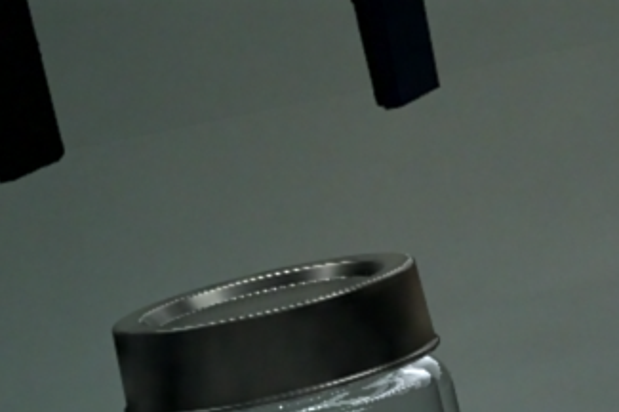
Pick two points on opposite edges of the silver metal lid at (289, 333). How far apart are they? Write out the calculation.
True size: about 7.0 cm
Edge pixels: (120, 371), (426, 303)
Size in the image = sqrt((426 - 120)^2 + (371 - 303)^2) = 313 px
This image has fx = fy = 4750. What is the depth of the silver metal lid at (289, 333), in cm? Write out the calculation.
Distance = focal length * true size / size in the image = 4750 * 7.0 / 313 = 106.2 cm
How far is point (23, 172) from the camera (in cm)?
108.0
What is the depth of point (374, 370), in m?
1.050
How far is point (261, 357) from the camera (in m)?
1.043
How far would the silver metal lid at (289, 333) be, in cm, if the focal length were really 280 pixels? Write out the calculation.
Distance = focal length * true size / size in the image = 280 * 7.0 / 313 = 6.3 cm
